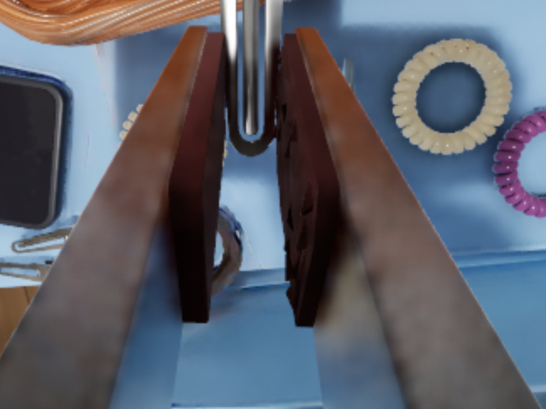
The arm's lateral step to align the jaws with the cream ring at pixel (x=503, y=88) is 117 mm to the right.
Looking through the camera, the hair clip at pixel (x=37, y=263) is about 214 mm away.
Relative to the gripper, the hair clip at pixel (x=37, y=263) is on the left.
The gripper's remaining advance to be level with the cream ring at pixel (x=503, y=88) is 104 mm.
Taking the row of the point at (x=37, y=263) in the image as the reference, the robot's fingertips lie above it.
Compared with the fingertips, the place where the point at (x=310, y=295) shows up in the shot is lower.
